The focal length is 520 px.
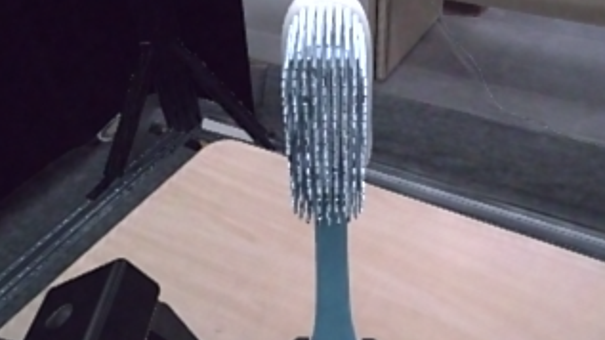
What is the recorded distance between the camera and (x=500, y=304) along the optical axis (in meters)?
0.40

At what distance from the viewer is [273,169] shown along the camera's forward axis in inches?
21.46

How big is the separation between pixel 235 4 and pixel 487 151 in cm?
80.8

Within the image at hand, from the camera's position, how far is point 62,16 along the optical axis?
1450mm

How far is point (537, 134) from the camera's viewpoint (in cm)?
153.7

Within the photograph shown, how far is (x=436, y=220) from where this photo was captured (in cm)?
47.2

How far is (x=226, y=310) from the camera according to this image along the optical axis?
16.42 inches

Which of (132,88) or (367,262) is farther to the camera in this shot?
(132,88)

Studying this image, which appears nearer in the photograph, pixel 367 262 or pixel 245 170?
pixel 367 262

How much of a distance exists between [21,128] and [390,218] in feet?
4.04

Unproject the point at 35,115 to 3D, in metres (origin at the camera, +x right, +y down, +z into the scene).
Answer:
(-0.686, -0.137, 1.412)

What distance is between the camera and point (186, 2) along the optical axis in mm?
1525

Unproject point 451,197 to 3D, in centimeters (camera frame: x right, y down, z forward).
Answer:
(39.2, 7.4, 133.7)

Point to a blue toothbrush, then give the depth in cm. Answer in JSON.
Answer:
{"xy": [325, 111], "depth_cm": 6.1}

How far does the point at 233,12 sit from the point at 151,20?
0.21m

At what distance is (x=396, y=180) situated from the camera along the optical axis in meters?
1.40

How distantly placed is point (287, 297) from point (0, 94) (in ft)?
3.91

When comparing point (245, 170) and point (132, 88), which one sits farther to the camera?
point (132, 88)
